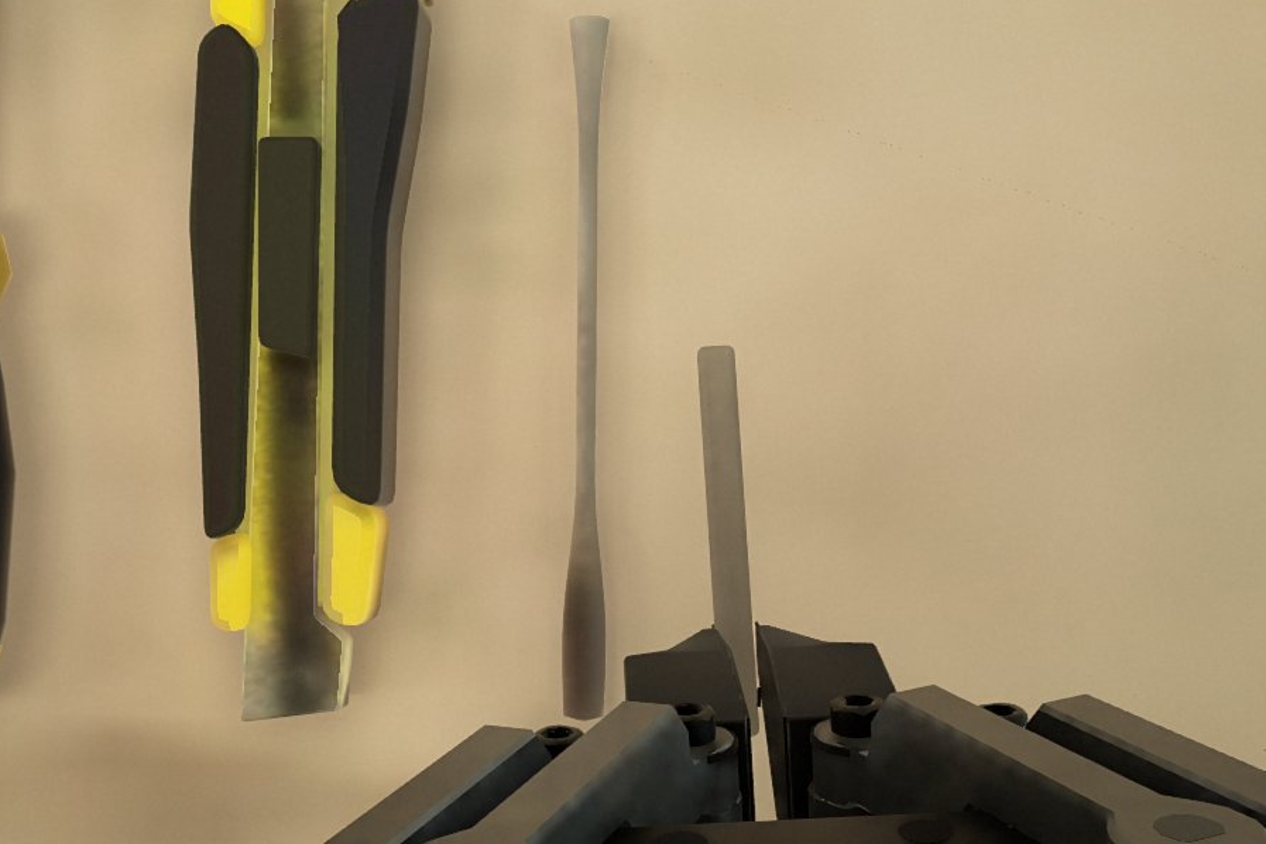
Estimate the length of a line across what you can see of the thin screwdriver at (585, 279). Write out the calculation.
Actual size ≈ 12.2 cm
Endpoints: (583, 720), (587, 15)
Size in the image = sqrt((587 - 583)^2 + (720 - 15)^2) = 705 px
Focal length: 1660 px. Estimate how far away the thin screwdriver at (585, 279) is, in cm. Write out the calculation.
Distance = focal length * actual size / size in the image = 1660 * 12.2 / 705 = 28.7 cm
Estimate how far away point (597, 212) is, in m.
0.293
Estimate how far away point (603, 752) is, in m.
0.141
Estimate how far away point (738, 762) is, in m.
0.170
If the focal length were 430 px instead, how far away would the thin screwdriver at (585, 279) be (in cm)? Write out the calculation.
Distance = focal length * actual size / size in the image = 430 * 12.2 / 705 = 7.4 cm
